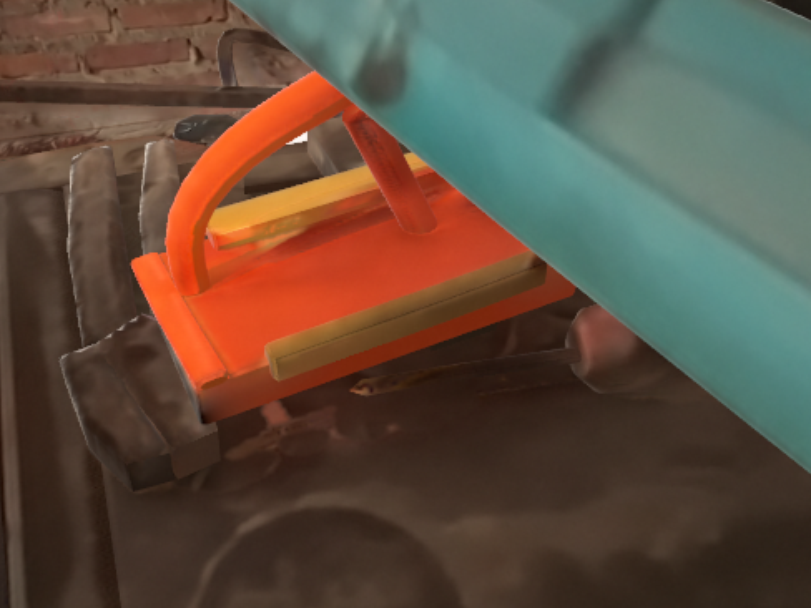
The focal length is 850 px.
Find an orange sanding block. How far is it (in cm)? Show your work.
Location: (253, 276)
Opposite edges: (286, 88), (383, 361)
Apparent size = sqrt((383 - 286)^2 + (361 - 88)^2) = 290 px
Actual size ≈ 9.7 cm
Depth = focal length * actual size / apparent size = 850 * 9.7 / 290 = 28.4 cm
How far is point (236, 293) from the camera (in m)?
0.29
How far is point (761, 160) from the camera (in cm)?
10.4
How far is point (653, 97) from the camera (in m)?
0.12
